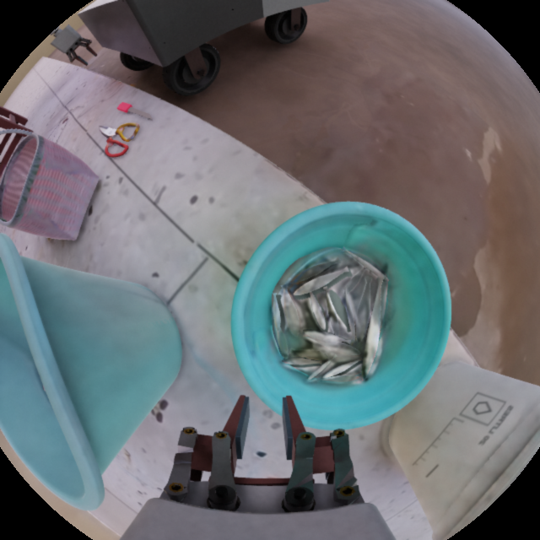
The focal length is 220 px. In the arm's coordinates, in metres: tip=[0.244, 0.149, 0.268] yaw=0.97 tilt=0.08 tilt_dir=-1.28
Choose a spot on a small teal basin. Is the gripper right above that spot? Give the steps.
Small teal basin: pixel (369, 399)
Going straight down, the gripper lands at: (273, 349)
Gap right in the picture ≈ 0.148 m
Gap up in the picture ≈ -0.076 m
Picture right, in the arm's axes = (cos(yaw), sin(yaw)) = (cos(0.97), sin(0.97)) = (0.565, 0.825)
Picture up, in the arm's axes = (-sin(yaw), cos(yaw)) = (-0.825, 0.565)
Move = gap right * picture right + gap up * picture up = 0.148 * (0.565, 0.825) + (-0.076) * (-0.825, 0.565) = (0.146, 0.079) m
New position = tip + move = (0.244, 0.149) + (0.146, 0.079) = (0.390, 0.228) m
Length of the move = sqrt(0.146^2 + 0.079^2) = 0.166 m
Lined up (within 0.02 m)? 0.166 >= 0.02, so no
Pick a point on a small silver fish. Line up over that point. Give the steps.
Small silver fish: pixel (375, 315)
Going straight down, the gripper lands at: (273, 349)
Gap right in the picture ≈ 0.161 m
Gap up in the picture ≈ 0.050 m
Picture right, in the arm's axes = (cos(yaw), sin(yaw)) = (cos(0.97), sin(0.97)) = (0.565, 0.825)
Picture up, in the arm's axes = (-sin(yaw), cos(yaw)) = (-0.825, 0.565)
Move = gap right * picture right + gap up * picture up = 0.161 * (0.565, 0.825) + 0.050 * (-0.825, 0.565) = (0.050, 0.161) m
New position = tip + move = (0.244, 0.149) + (0.050, 0.161) = (0.294, 0.310) m
Length of the move = sqrt(0.050^2 + 0.161^2) = 0.169 m
Lined up before the move (within 0.02 m)? 0.169 >= 0.02, so no
